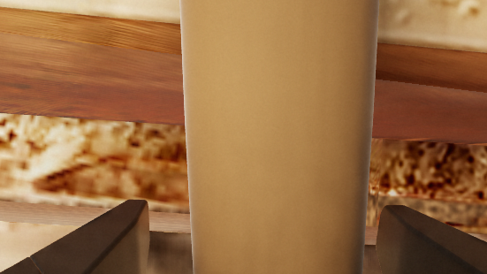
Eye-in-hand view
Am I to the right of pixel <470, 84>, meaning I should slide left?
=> No
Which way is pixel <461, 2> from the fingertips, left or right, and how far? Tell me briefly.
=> My estimate is 4.9 cm to the right.
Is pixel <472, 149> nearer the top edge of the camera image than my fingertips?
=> Yes.
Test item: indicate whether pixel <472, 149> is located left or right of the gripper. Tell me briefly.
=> Right, as far as I can tell.
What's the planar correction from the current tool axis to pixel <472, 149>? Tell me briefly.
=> It's 13.5 cm to the right and 5.3 cm down.
